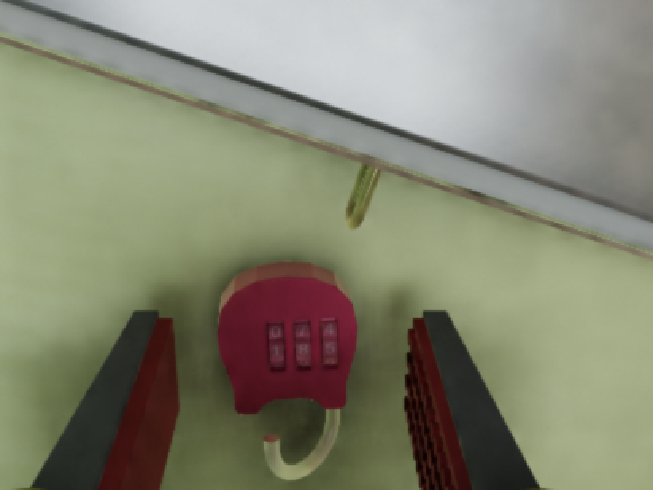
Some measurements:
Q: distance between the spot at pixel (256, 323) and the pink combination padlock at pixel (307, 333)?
1.1 centimeters
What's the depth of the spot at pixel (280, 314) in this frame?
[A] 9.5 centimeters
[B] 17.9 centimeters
B
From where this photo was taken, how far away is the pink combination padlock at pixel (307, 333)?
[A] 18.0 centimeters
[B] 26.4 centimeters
A
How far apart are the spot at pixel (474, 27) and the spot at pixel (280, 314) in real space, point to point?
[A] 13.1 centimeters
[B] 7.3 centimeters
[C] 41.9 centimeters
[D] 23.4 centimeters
B
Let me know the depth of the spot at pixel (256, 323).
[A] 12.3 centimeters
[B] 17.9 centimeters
B
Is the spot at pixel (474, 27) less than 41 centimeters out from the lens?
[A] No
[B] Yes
B
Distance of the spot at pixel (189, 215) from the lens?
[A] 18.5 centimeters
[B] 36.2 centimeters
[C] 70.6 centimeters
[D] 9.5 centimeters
A
